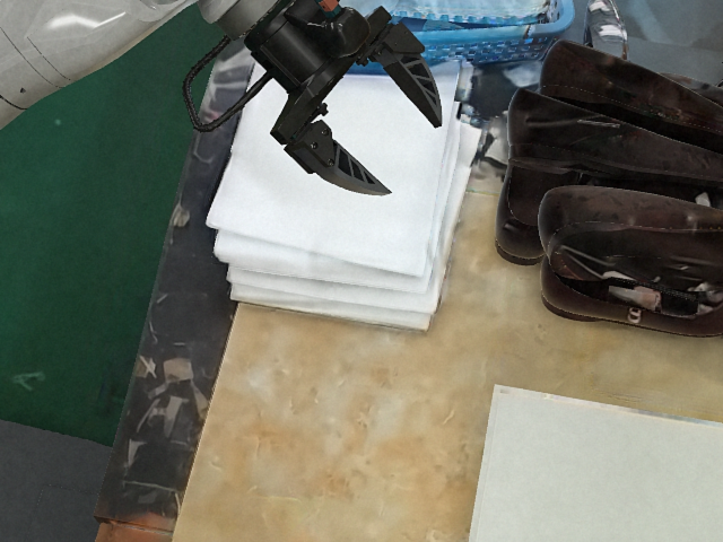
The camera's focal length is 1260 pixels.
Operator: Which has the larger depth value, the spot at pixel <94, 199> or the white cloth seen at <229, 247>?
Robot: spot at pixel <94, 199>
Operator: Estimate how far from the lens the dark brown shoe seen at <539, 141> is. (in m)
Robot: 1.21
Operator: Which is closest to the camera between the spot at pixel <629, 172> and the spot at pixel <49, 365>?
Robot: spot at pixel <629, 172>
Operator: how much farther is the spot at pixel <17, 538> compared to the spot at pixel <658, 489>
(in m)
Robot: 0.74
Operator: Find the distance between the spot at pixel <617, 138> and the camera. (in m)
Robot: 1.20
